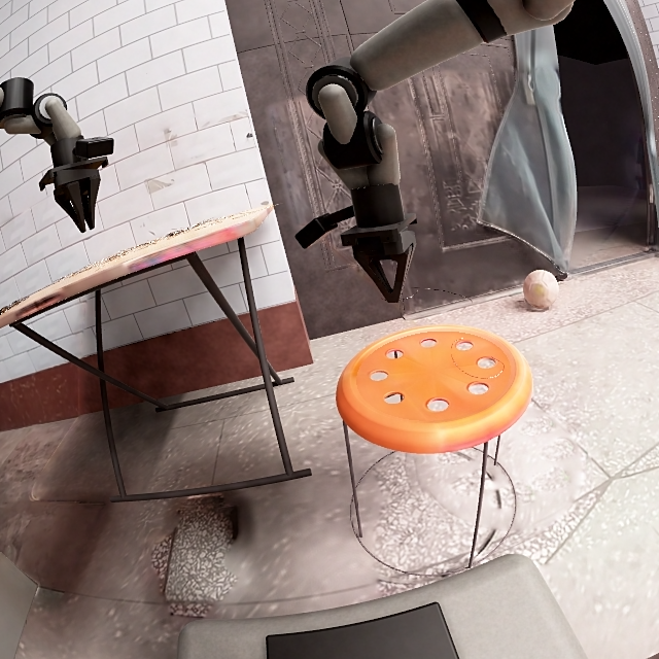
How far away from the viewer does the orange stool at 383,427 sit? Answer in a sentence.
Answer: I'd estimate 378 millimeters.
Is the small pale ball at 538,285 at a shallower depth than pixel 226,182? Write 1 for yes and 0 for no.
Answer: 0
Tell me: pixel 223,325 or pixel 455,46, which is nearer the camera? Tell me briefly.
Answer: Pixel 455,46, I think.
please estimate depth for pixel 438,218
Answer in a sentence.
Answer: It's about 1273 millimeters away.
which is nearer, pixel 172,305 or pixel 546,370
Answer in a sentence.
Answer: Pixel 546,370 is the nearer one.
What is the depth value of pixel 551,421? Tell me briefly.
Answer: Estimated at 691 millimeters.
